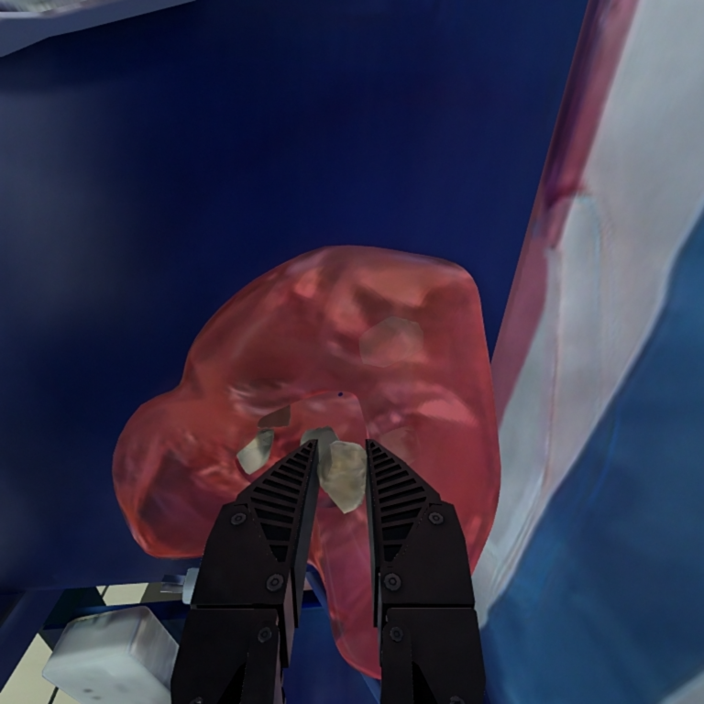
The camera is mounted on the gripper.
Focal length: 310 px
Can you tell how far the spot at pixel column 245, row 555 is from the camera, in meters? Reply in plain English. In this image, the depth of the spot at pixel column 245, row 555 is roughly 0.093 meters.
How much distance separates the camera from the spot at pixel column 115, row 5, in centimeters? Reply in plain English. The spot at pixel column 115, row 5 is at a depth of 10.6 centimeters.
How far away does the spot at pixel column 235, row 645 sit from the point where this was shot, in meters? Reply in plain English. The distance from the camera to the spot at pixel column 235, row 645 is 0.071 meters.
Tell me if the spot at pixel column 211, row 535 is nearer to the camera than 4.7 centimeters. no
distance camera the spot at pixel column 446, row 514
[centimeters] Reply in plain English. The spot at pixel column 446, row 514 sits 10.8 centimeters from the camera.
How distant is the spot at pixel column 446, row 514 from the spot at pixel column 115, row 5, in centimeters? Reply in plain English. Straight-line distance, the spot at pixel column 115, row 5 to the spot at pixel column 446, row 514: 20.6 centimeters.
